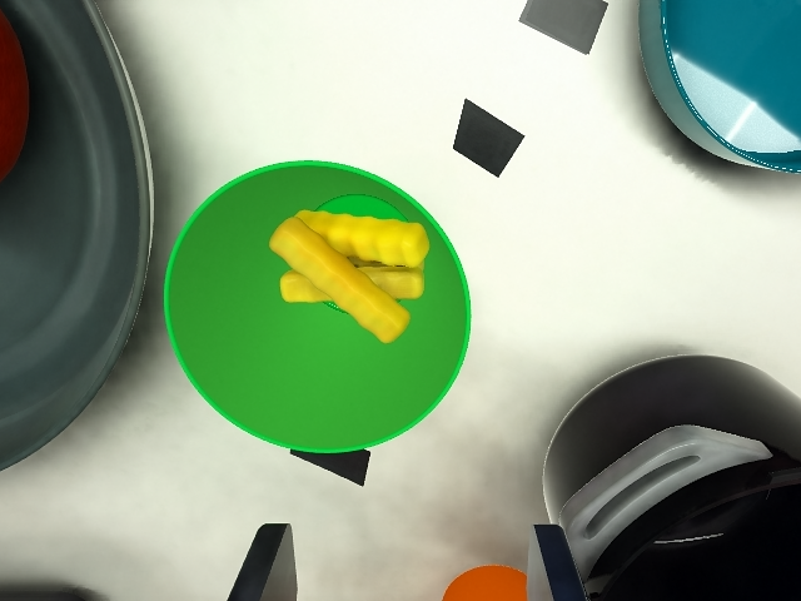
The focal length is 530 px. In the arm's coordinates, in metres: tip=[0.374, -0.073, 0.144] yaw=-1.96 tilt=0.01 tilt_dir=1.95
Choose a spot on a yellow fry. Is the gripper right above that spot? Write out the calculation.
Yellow fry: pixel (311, 244)
Where the gripper would land: (422, 360)
Gap right in the picture ≈ -0.034 m
Gap up in the picture ≈ 0.057 m
Picture right, in the arm's axes = (cos(yaw), sin(yaw)) = (cos(-1.96), sin(-1.96)) = (-0.379, -0.925)
Picture up, in the arm's axes = (-sin(yaw), cos(yaw)) = (0.925, -0.379)
Move = gap right · picture right + gap up · picture up = -0.034 · (-0.379, -0.925) + 0.057 · (0.925, -0.379) = (0.066, 0.010) m
Target = tip + move = (0.374, -0.073) + (0.066, 0.010) = (0.440, -0.063) m
Length of the move = √(0.066² + 0.010²) = 0.067 m
Lined up (within 0.02 m)? 0.067 ≥ 0.02, so no
